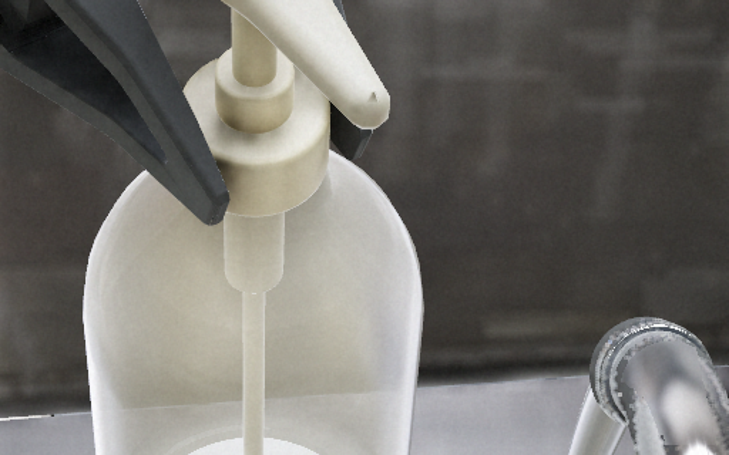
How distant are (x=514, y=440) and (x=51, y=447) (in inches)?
9.02

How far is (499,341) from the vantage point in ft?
4.130

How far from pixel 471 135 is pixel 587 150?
2.21 inches

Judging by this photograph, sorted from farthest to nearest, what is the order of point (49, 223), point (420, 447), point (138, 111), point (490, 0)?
point (420, 447), point (49, 223), point (490, 0), point (138, 111)

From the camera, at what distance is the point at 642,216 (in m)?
1.190

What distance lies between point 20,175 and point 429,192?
0.188 metres

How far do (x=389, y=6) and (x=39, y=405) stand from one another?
315 millimetres

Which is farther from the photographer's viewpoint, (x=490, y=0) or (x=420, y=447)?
(x=420, y=447)

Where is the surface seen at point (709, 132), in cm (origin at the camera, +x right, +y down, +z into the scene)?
(15.8, -4.3, 114.5)

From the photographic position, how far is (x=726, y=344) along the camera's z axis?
1.274m

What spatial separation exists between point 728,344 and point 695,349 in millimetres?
740

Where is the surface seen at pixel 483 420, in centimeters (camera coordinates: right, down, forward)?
(5.9, 9.6, 125.1)

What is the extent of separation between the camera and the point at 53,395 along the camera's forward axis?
1248 mm

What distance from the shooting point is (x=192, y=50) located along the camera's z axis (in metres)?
1.066

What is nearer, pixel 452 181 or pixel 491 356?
pixel 452 181

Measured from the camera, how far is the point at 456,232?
1185 mm

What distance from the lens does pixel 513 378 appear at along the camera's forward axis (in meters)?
1.263

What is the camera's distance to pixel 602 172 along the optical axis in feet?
3.807

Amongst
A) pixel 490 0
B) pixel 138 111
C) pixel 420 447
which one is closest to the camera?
pixel 138 111

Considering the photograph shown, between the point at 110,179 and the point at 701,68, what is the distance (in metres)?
0.269

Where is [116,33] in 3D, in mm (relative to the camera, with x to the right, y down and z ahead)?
(-48, -38, 488)

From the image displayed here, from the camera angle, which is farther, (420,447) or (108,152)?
(420,447)

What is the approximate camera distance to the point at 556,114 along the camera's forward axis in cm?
112.4
